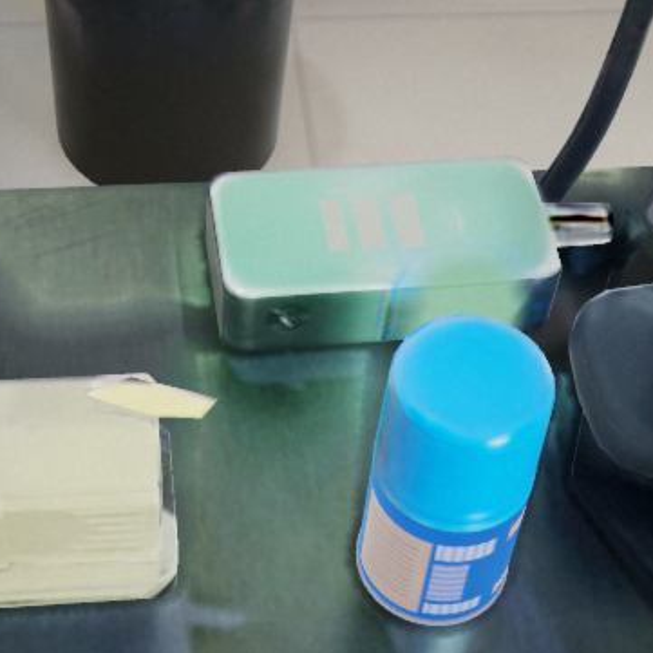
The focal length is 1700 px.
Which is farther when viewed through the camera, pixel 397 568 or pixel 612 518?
pixel 612 518

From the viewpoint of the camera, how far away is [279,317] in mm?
488

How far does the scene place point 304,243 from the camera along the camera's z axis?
0.500 metres

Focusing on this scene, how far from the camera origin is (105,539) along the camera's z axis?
428 millimetres

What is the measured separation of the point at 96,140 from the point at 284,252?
1.071 m

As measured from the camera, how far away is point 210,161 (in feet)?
5.084

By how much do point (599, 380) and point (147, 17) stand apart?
0.984m

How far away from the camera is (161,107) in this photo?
58.29 inches

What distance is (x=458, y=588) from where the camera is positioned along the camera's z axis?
0.439 m

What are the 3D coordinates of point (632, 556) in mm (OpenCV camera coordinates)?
(83, 62, 465)

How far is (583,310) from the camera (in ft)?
1.627

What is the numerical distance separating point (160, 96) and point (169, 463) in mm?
1047

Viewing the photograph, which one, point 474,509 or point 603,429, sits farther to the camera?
point 603,429

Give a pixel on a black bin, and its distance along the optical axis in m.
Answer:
[145, 38], 1.417 m

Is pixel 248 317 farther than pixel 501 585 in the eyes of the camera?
Yes

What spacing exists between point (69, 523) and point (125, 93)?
1088 mm

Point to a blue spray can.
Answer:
(393, 558)

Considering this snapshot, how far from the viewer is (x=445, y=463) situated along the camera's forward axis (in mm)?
396

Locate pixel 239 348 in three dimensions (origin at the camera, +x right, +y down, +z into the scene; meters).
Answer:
(-0.026, 0.006, 0.503)
